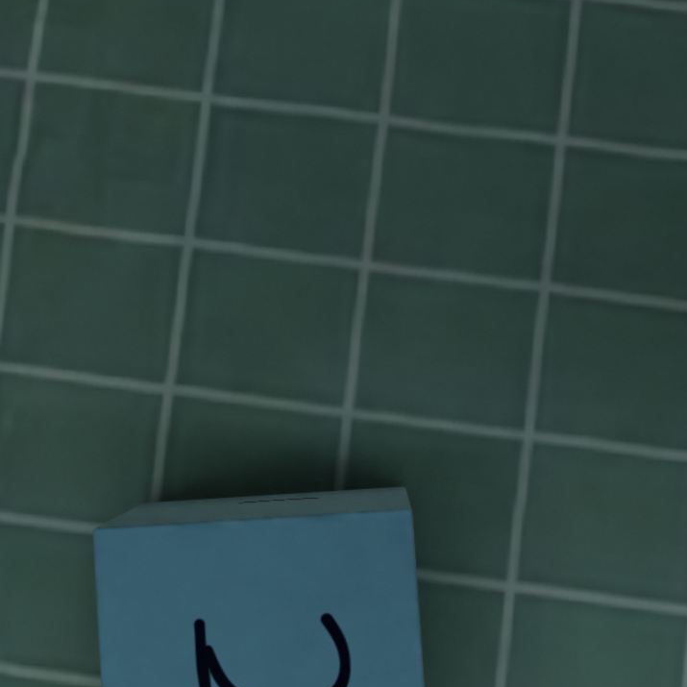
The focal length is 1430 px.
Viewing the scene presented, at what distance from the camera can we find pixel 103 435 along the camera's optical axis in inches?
14.73

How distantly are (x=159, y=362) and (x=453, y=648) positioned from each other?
0.346ft

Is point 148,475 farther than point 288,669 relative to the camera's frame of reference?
Yes

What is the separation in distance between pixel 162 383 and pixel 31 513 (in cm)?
4.8

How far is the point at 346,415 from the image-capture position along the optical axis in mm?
373

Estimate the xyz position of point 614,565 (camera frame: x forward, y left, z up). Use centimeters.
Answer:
(37.0, -6.9, -5.7)

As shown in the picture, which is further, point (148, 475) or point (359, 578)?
point (148, 475)

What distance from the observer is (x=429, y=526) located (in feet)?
1.219

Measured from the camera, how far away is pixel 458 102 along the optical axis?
374mm

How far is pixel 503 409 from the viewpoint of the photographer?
0.372 metres

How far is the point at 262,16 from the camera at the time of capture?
37.6 centimetres

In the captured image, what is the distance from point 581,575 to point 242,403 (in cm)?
9.8

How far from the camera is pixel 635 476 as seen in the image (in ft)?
1.216

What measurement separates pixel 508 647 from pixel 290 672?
85 millimetres

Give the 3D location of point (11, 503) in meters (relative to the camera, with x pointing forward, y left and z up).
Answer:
(0.374, 0.087, -0.042)

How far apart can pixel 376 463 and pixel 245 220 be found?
0.237ft

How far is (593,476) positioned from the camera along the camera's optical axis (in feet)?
1.217

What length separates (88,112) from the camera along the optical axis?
37.7cm

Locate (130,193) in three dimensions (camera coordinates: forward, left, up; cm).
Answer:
(37.6, 5.6, 4.0)

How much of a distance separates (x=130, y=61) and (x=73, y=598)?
14.2 centimetres
